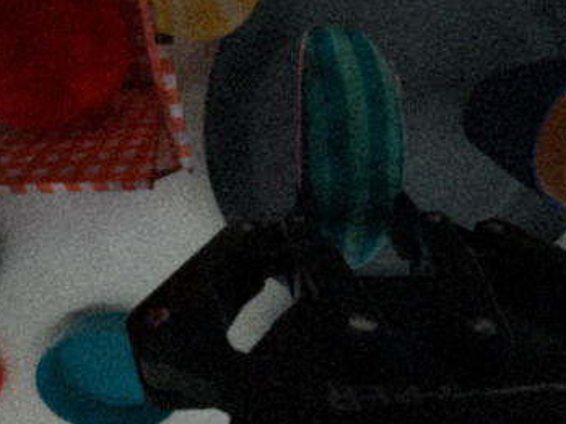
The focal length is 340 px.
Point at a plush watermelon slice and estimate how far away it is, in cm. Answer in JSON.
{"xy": [337, 169], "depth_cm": 13.9}
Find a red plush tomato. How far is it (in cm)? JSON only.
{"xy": [62, 33], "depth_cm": 13.1}
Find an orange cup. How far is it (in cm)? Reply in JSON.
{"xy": [563, 127], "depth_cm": 13.5}
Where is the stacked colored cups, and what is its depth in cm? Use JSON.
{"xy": [508, 116], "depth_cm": 16.8}
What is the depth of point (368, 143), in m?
0.136
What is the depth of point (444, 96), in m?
0.219
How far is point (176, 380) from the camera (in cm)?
8.1
